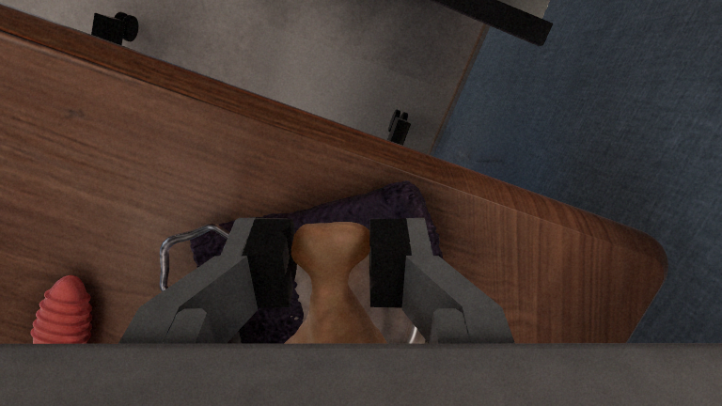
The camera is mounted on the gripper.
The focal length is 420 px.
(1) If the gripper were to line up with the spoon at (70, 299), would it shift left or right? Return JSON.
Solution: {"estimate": "left"}
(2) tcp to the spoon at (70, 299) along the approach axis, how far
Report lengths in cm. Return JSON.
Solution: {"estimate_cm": 4.1}
